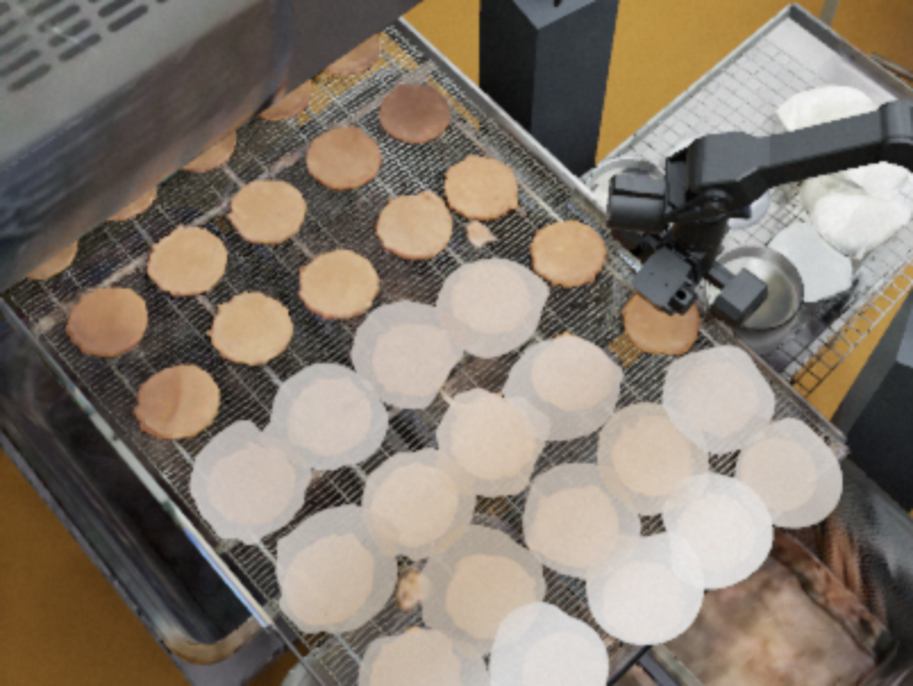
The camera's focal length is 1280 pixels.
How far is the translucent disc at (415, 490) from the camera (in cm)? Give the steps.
Actual span: about 11.9 cm
Edge pixels: (392, 456), (452, 542)
Apparent span = sqrt((452 - 392)^2 + (542 - 456)^2) = 105 px
Depth = focal length * actual span / apparent span = 1280 * 11.9 / 105 = 145.1 cm
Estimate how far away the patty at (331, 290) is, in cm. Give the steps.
Actual span: about 9.0 cm
Edge pixels: (306, 308), (369, 265)
Apparent span = sqrt((369 - 306)^2 + (308 - 265)^2) = 76 px
Depth = focal length * actual span / apparent span = 1280 * 9.0 / 76 = 151.6 cm
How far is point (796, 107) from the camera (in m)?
1.998
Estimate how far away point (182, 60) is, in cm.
142.0
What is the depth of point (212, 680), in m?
1.662
